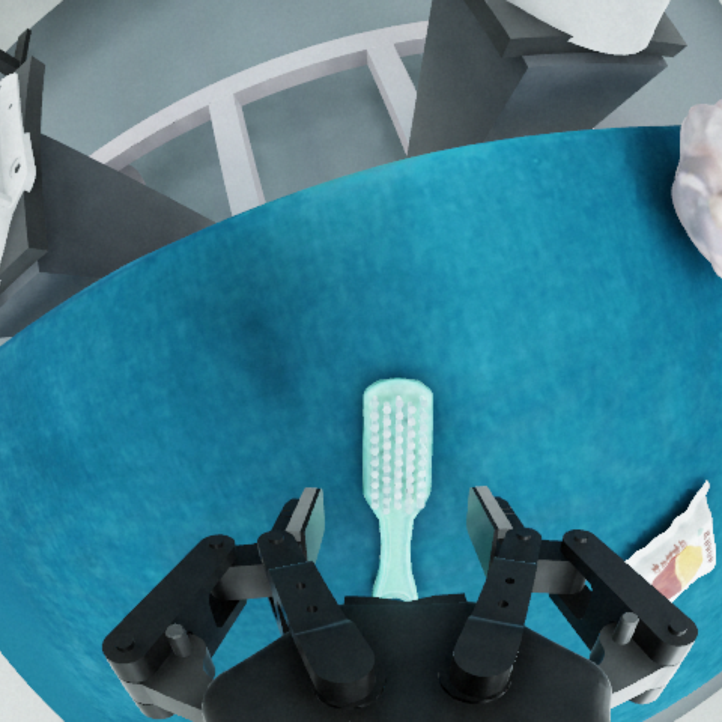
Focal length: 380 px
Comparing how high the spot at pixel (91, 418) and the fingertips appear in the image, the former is higher.
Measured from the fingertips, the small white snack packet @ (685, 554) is 0.231 m away.
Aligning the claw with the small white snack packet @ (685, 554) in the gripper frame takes 0.214 m to the right and 0.082 m down.
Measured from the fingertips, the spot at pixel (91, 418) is 0.207 m away.
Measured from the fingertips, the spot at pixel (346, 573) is 0.096 m away.
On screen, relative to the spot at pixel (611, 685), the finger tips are higher.
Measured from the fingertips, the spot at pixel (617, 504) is 0.164 m away.
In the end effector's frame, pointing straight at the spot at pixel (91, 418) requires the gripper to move up.
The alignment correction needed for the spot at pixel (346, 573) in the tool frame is 0.028 m to the left and 0.077 m down.
